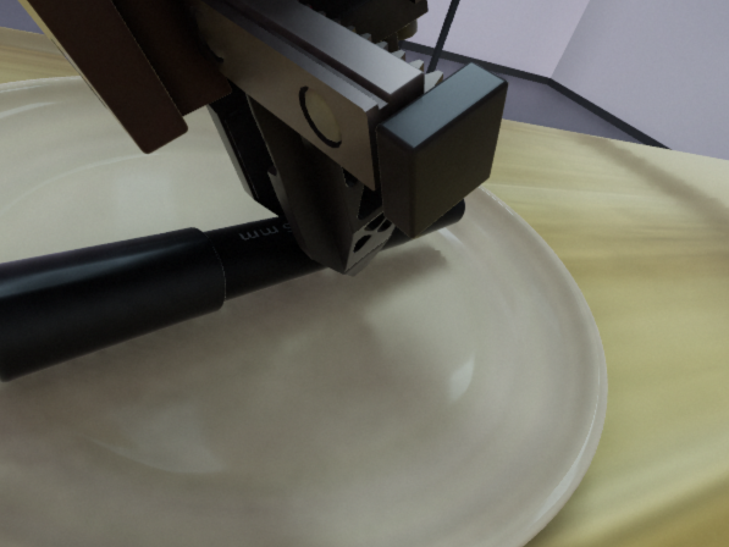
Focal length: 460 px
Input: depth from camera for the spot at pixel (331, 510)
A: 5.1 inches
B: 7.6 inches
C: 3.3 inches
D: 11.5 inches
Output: C
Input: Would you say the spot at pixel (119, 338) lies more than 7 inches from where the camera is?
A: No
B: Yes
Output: A
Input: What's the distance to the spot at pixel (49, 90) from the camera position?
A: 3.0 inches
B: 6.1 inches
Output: B
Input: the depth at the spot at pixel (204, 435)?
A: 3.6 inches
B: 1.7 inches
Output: A
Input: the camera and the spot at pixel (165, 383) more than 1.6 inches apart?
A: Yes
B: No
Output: A
